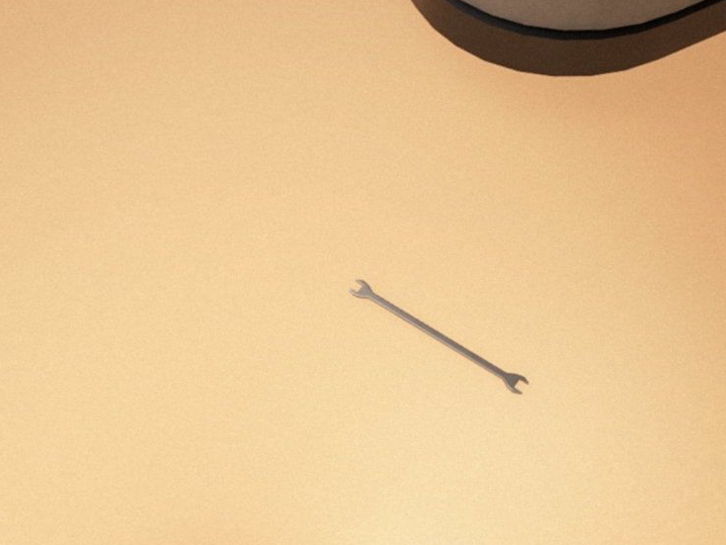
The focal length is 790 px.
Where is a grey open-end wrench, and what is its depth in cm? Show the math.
Position in the image: (364, 291)
Opposite edges: (359, 289), (516, 383)
Size in pixels = √((516 - 359)² + (383 - 289)²) = 183 px
Real size ≈ 14.9 cm
Depth = focal length × real size / size in pixels = 790 × 14.9 / 183 = 64.3 cm
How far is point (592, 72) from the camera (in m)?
0.648
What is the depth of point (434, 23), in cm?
68.1
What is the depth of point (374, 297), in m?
0.648
